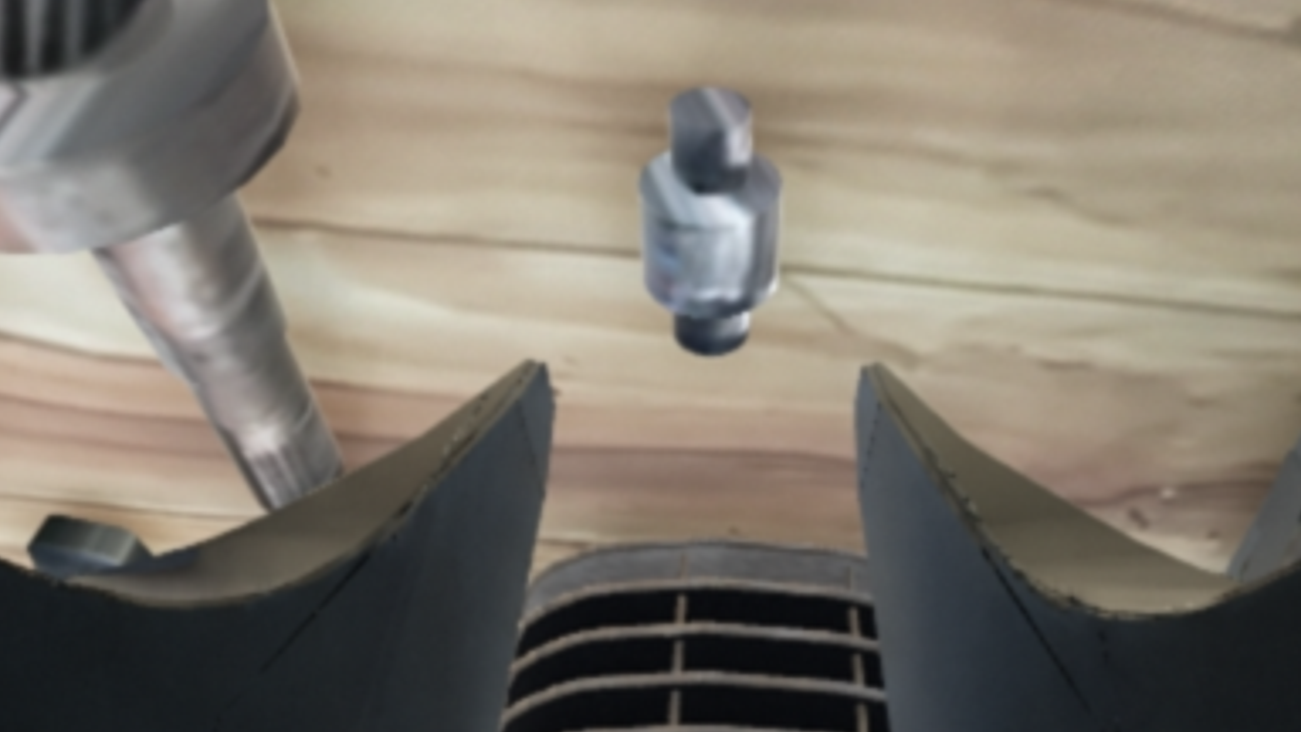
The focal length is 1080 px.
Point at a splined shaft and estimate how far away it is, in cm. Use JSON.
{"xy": [123, 42], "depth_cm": 12.8}
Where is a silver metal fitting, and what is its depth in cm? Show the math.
Pixel: (706, 259)
Edges: (641, 221), (778, 221)
Size in the image = 778 − 641 = 137 px
Real size ≈ 2.0 cm
Depth = focal length × real size / size in the image = 1080 × 2.0 / 137 = 15.8 cm
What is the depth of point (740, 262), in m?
0.162
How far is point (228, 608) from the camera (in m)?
0.063
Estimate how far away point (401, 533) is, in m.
0.091
